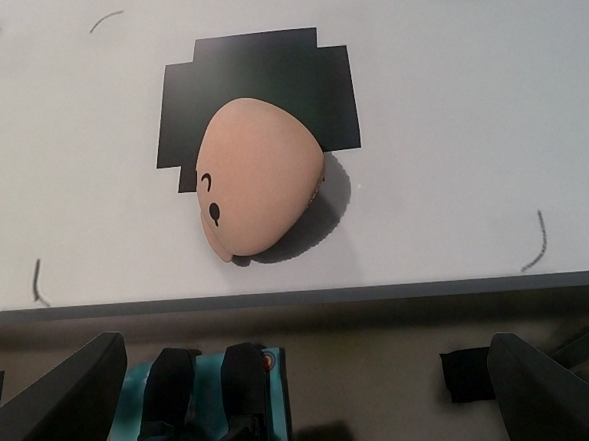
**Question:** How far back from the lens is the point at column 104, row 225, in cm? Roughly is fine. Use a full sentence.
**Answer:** In camera coordinates, the point at column 104, row 225 has a depth of 33 cm.

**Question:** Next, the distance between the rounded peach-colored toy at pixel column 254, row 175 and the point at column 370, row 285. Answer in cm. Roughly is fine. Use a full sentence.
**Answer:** The rounded peach-colored toy at pixel column 254, row 175 and the point at column 370, row 285 sit about 10 cm from each other.

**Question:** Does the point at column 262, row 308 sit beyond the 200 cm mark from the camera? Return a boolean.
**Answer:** false

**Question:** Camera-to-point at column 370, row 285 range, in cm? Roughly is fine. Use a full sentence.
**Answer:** The point at column 370, row 285 lies at roughly 30 cm from the camera.

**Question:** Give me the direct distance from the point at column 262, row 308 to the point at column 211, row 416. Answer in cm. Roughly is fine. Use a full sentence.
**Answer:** The distance from the point at column 262, row 308 to the point at column 211, row 416 is 24 cm.

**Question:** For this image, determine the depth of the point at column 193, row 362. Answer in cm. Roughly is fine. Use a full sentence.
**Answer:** Along the camera's viewing axis, the point at column 193, row 362 is 98 cm out.

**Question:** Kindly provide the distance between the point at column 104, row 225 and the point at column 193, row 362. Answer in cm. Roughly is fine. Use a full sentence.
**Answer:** distance from the point at column 104, row 225 to the point at column 193, row 362 is roughly 72 cm

